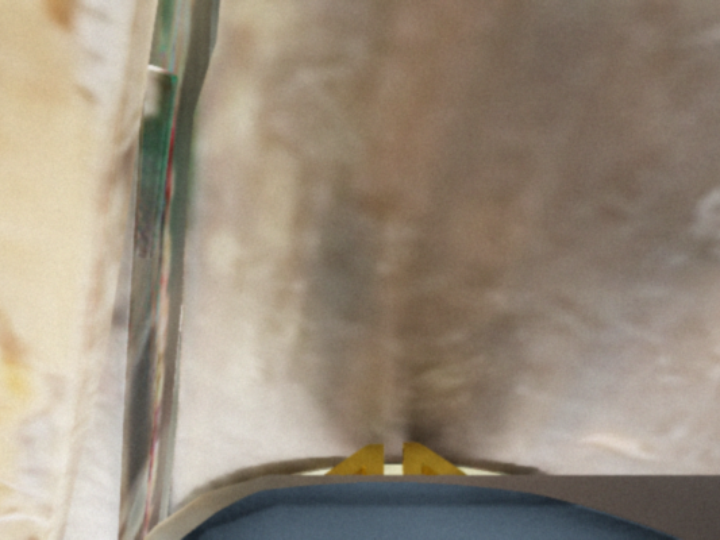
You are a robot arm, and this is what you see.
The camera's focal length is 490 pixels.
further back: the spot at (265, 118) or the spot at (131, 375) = the spot at (131, 375)
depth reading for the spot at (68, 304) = 99 mm
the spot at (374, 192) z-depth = 88 mm
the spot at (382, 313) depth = 100 mm
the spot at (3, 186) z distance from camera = 88 mm
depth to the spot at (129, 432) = 129 mm
